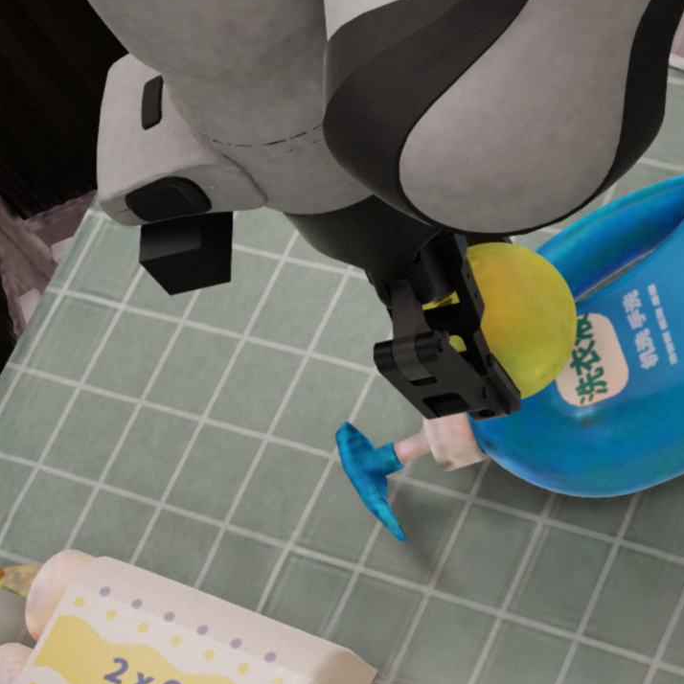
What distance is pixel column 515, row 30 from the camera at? 655 millimetres.
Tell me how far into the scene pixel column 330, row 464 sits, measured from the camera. 1127 millimetres.
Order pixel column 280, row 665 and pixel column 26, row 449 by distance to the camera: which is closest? Pixel column 280, row 665.
